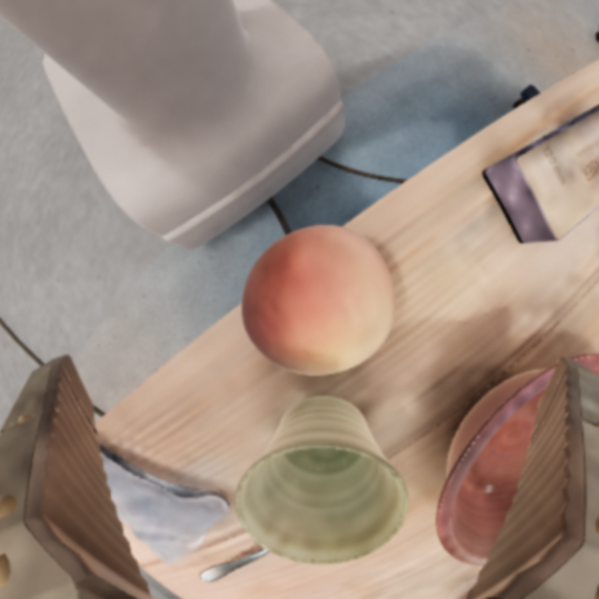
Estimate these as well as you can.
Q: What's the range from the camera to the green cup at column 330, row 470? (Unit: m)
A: 0.204
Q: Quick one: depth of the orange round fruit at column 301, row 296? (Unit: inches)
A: 5.0
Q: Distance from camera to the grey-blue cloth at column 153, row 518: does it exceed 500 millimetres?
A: no
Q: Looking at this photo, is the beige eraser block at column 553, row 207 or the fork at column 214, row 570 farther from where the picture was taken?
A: fork
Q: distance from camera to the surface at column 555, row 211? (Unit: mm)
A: 139
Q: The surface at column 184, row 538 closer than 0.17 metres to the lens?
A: no
